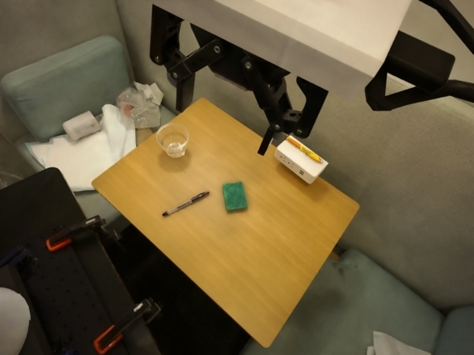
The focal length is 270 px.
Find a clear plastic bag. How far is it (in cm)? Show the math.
Position in the image: (144, 101)
Edges: (118, 107), (160, 102)
Apparent span = sqrt((160 - 118)**2 + (107 - 102)**2) = 42 px
Actual span ~ 19.1 cm
Distance from the camera = focal length * actual span / apparent span = 270 * 19.1 / 42 = 122.8 cm
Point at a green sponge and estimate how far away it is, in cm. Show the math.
Position in the image: (239, 202)
Edges: (232, 182), (237, 209)
Apparent span = sqrt((237 - 232)**2 + (209 - 182)**2) = 27 px
Actual span ~ 8.4 cm
Distance from the camera = focal length * actual span / apparent span = 270 * 8.4 / 27 = 84.0 cm
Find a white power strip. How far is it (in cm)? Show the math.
Position in the image: (296, 164)
Edges: (280, 143), (319, 174)
Apparent span = sqrt((319 - 280)**2 + (174 - 143)**2) = 50 px
Actual span ~ 14.4 cm
Distance from the camera = focal length * actual span / apparent span = 270 * 14.4 / 50 = 77.8 cm
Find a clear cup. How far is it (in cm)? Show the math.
Position in the image: (166, 142)
Edges: (156, 135), (189, 135)
Apparent span = 189 - 156 = 33 px
Actual span ~ 9.6 cm
Distance from the camera = focal length * actual span / apparent span = 270 * 9.6 / 33 = 78.5 cm
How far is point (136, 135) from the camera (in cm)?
118.8
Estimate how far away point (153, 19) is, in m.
0.204
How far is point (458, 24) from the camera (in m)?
0.123
